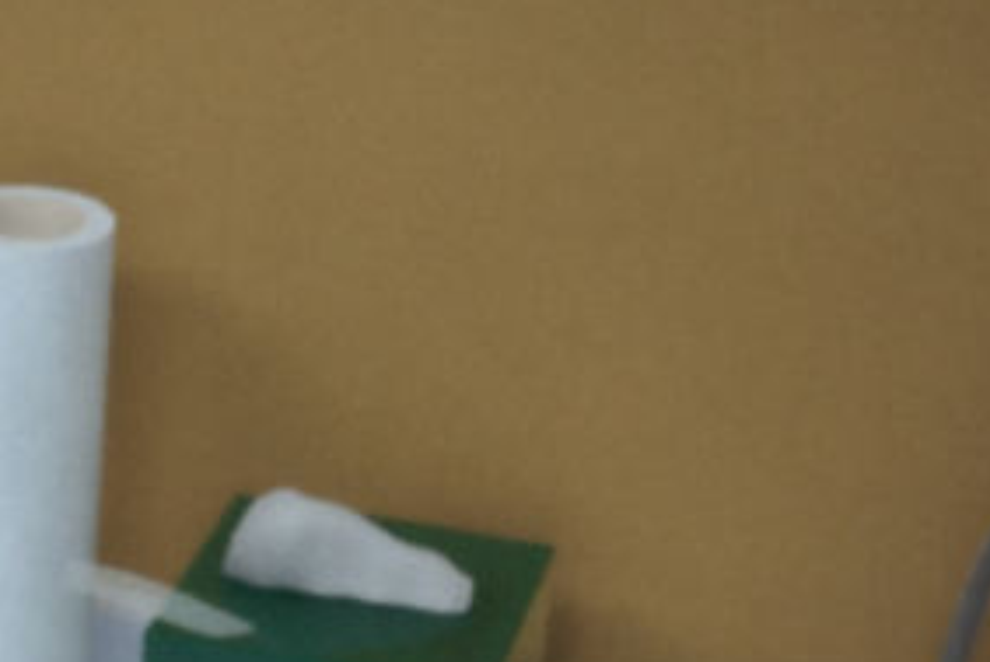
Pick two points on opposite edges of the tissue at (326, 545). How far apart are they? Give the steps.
Physical size ≈ 7.3 cm
Opposite edges: (234, 532), (454, 564)
Size in the image = √((454 - 234)² + (564 - 532)²) = 222 px
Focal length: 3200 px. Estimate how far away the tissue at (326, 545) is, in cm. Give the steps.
Distance = focal length · physical size / size in the image = 3200 · 7.3 / 222 = 105.2 cm
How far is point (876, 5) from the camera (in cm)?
101.2
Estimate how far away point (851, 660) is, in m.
1.11
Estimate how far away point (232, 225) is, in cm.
112.8
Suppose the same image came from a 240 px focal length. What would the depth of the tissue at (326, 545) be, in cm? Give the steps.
Distance = focal length · physical size / size in the image = 240 · 7.3 / 222 = 7.9 cm
